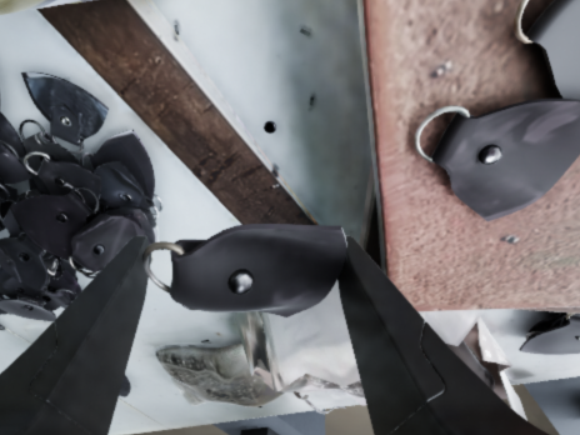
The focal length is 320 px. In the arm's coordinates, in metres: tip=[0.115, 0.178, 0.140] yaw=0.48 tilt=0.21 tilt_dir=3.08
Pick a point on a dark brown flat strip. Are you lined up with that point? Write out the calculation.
Dark brown flat strip: at (156, 56)
Where the gripper would land: (278, 110)
Offset right in the image ≈ -0.076 m
Offset up in the image ≈ 0.032 m
Image right, in the arm's axes = (cos(yaw), sin(yaw)) = (cos(0.48), sin(0.48)) = (0.887, 0.462)
Image up, in the arm's axes = (-sin(yaw), cos(yaw)) = (-0.462, 0.887)
Move = offset right × image right + offset up × image up = -0.076 × (0.887, 0.462) + 0.032 × (-0.462, 0.887) = (-0.082, -0.007) m
New position = tip + move = (0.115, 0.178) + (-0.082, -0.007) = (0.033, 0.171) m
Length of the move = √((-0.082)² + (-0.007)²) = 0.082 m
Lined up (within 0.02 m)? 0.082 ≥ 0.02, so no
